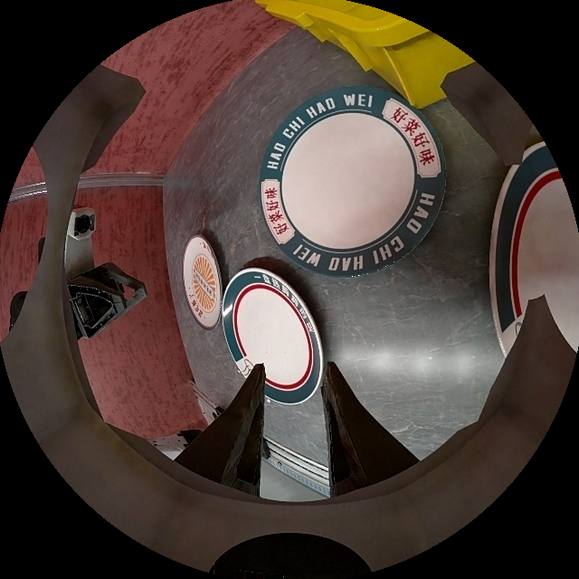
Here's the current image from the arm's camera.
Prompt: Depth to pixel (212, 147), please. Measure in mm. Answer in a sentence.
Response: Seen from the camera, pixel (212, 147) lies at a depth of 291 mm.

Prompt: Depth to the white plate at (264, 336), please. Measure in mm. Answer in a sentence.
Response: Seen from the camera, the white plate at (264, 336) lies at a depth of 258 mm.

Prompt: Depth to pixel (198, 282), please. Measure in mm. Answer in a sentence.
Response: Seen from the camera, pixel (198, 282) lies at a depth of 375 mm.

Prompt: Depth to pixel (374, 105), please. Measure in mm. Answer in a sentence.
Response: Seen from the camera, pixel (374, 105) lies at a depth of 109 mm.

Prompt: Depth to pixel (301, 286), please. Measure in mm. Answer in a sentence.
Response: Seen from the camera, pixel (301, 286) lies at a depth of 211 mm.

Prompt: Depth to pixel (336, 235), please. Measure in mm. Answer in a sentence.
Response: Seen from the camera, pixel (336, 235) lies at a depth of 168 mm.

